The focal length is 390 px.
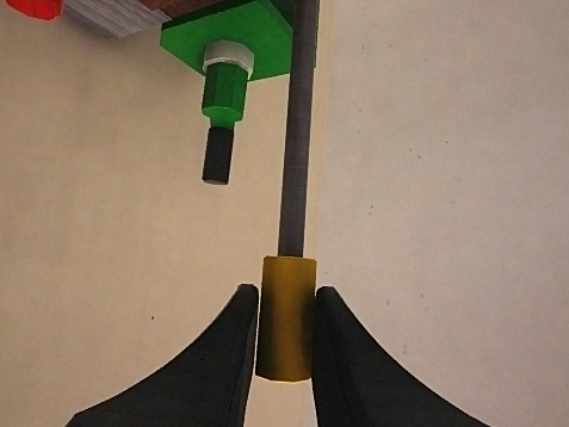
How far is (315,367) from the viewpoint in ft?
0.351

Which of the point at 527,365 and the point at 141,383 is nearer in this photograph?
the point at 141,383

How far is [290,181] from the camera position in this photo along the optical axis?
122mm

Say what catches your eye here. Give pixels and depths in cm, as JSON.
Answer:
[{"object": "crank", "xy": [221, 78], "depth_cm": 20.1}, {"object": "axle", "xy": [278, 314], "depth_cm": 11.2}]

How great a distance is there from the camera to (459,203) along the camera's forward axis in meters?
0.393

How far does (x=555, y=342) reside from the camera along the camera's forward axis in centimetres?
33.6

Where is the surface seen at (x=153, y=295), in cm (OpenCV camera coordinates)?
(-8.2, 5.1, 24.7)

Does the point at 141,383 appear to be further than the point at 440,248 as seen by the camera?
No

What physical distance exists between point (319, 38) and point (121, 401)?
0.477 m

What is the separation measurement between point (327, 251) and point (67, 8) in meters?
0.337

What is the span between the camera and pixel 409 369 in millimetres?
387

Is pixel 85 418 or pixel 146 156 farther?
pixel 146 156

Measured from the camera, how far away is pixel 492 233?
14.74 inches

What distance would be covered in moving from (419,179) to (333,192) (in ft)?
0.319

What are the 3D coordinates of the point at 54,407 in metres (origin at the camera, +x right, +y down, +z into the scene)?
(-0.112, 0.094, 0.194)

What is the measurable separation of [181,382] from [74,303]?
16.1 centimetres

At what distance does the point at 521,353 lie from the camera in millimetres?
346

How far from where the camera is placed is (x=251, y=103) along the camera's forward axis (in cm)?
34.3
